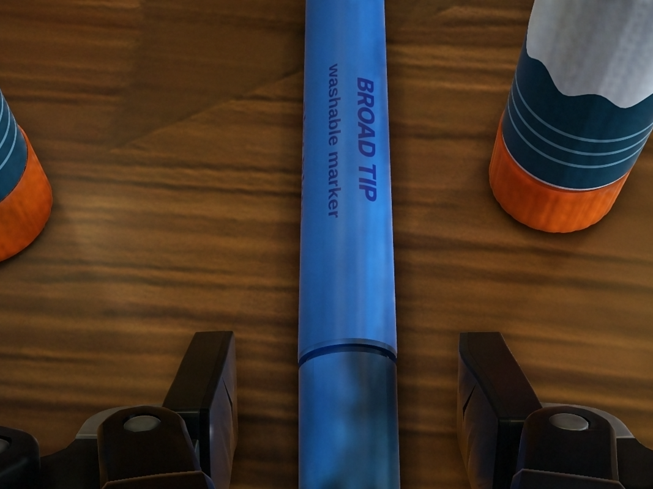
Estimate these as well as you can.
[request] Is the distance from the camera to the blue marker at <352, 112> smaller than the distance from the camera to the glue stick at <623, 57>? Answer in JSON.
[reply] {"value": false}
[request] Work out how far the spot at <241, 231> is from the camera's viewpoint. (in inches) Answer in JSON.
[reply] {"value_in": 7.4}
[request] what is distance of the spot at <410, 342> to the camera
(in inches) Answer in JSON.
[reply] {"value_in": 6.9}
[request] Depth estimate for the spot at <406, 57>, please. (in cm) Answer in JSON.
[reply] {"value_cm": 21.3}
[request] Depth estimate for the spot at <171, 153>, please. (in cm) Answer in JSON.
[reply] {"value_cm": 19.9}
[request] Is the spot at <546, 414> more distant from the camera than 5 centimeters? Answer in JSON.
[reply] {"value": true}
